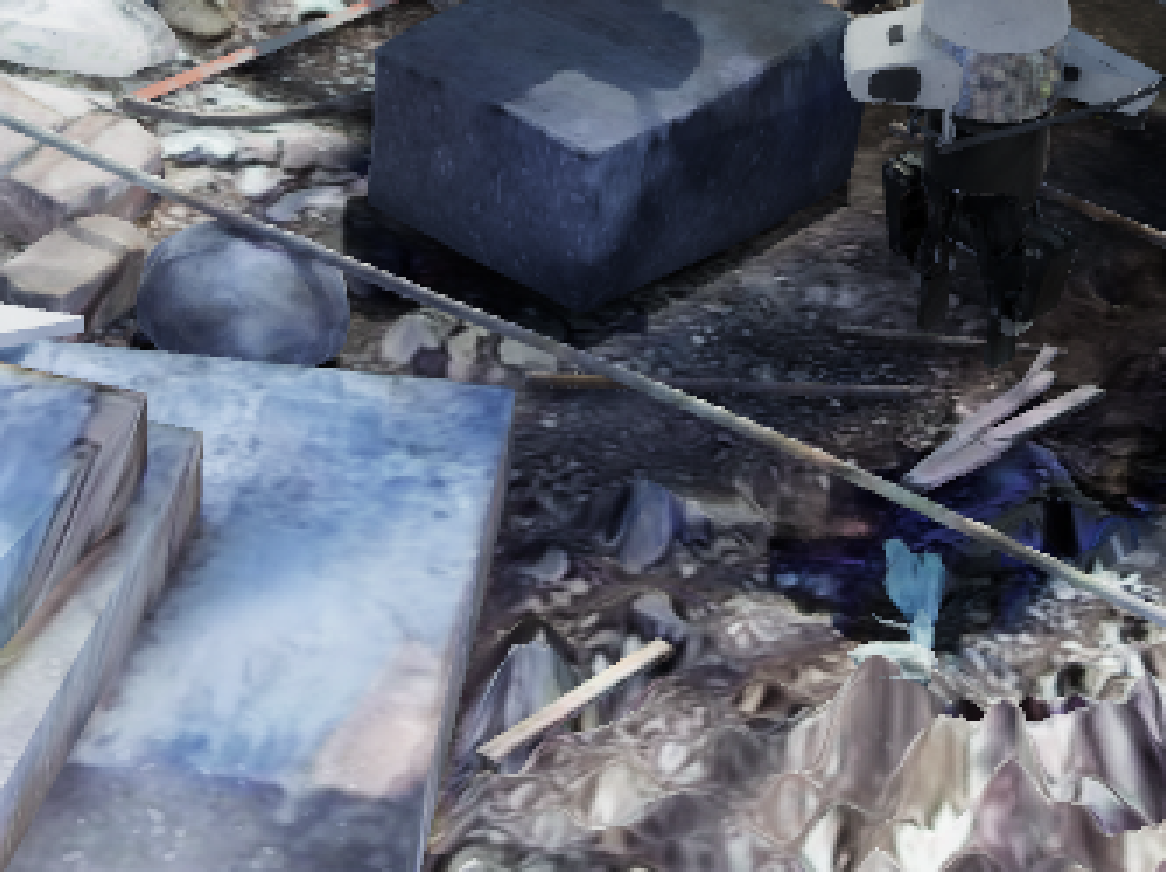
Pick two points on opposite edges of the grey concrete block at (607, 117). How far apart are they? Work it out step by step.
True span ≈ 31.9 cm
Endpoints: (402, 220), (833, 5)
Span in pixels = sqrt((833 - 402)^2 + (220 - 5)^2) = 482 px
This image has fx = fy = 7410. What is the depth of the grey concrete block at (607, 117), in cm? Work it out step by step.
Distance = focal length * true span / span in pixels = 7410 * 31.9 / 482 = 490.4 cm
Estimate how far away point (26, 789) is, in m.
4.008
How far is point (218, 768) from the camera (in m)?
4.090
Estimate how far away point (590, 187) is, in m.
4.597
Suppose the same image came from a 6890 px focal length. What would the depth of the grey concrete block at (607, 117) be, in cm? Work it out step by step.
Distance = focal length * true span / span in pixels = 6890 * 31.9 / 482 = 456.0 cm
